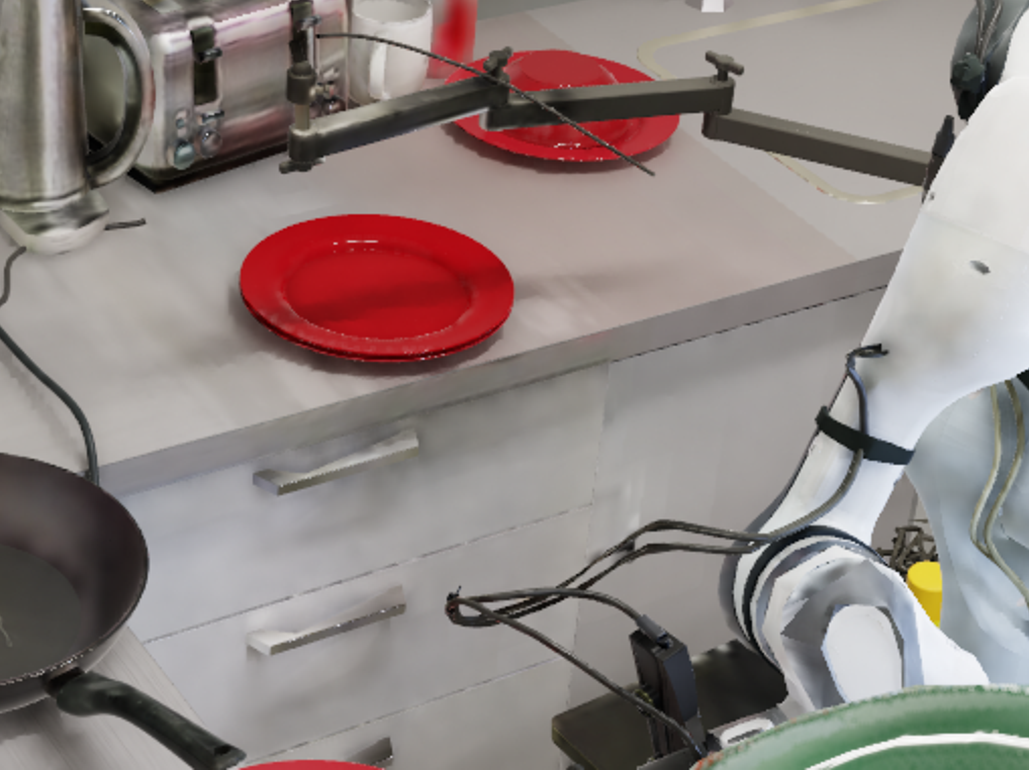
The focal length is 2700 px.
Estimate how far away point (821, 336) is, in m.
2.801
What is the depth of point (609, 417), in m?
2.685
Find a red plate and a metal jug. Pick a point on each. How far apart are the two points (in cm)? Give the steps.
Red plate: at (397, 271), depth: about 262.7 cm
Metal jug: at (27, 146), depth: about 262.5 cm
Difference in the image plane: about 38.0 cm
Depth difference = 262.7 - 262.5 = 0.2 cm
Straight-line distance = sqrt(difference in the image plane^2 + depth difference^2) = sqrt(38.0^2 + 0.2^2) = 38.0 cm
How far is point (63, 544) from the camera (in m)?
2.207
